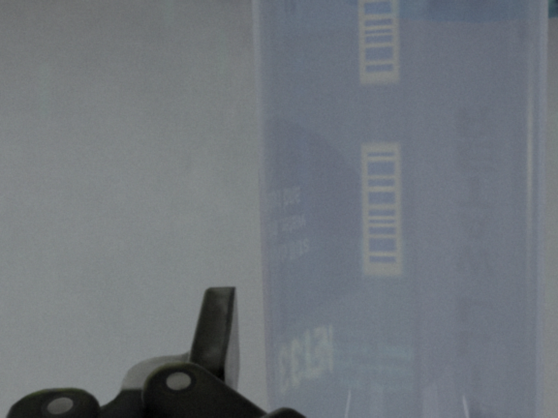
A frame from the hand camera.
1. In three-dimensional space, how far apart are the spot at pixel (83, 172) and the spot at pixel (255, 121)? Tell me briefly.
About 0.221 metres, straight-line.
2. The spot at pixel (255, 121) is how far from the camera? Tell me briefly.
Around 0.767 metres.
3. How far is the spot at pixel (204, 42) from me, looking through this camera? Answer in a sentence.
The camera is 0.708 metres from the spot at pixel (204, 42).
